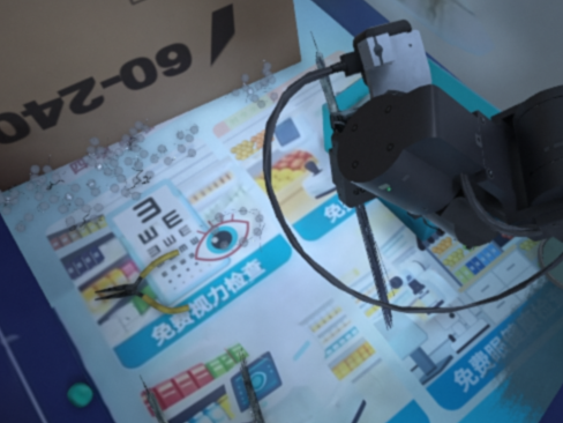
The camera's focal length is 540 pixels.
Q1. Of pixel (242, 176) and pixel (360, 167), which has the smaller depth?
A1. Measured from the camera, the closer of pixel (242, 176) and pixel (360, 167) is pixel (360, 167).

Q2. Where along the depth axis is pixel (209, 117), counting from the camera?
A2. The camera sees pixel (209, 117) at a depth of 84.0 centimetres.

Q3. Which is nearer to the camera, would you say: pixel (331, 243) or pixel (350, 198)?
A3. Comparing pixel (331, 243) with pixel (350, 198), the nearer to the camera is pixel (350, 198).

